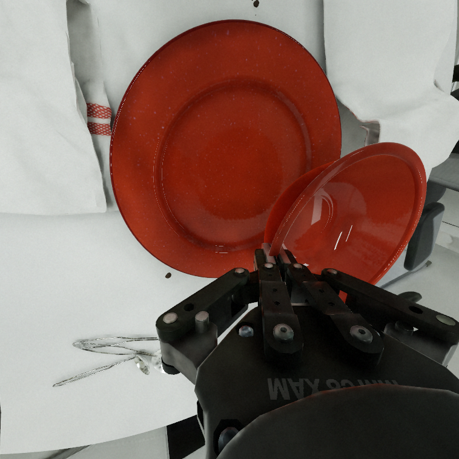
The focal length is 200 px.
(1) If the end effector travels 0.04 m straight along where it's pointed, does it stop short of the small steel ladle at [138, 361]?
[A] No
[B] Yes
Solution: [B] Yes
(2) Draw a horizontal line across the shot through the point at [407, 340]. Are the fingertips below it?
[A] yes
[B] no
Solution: [B] no
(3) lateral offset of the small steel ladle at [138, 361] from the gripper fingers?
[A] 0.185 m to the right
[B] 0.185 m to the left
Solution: [B] 0.185 m to the left
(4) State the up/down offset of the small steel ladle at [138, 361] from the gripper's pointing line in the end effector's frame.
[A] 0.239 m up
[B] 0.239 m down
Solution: [B] 0.239 m down
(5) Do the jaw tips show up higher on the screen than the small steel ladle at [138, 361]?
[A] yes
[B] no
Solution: [A] yes
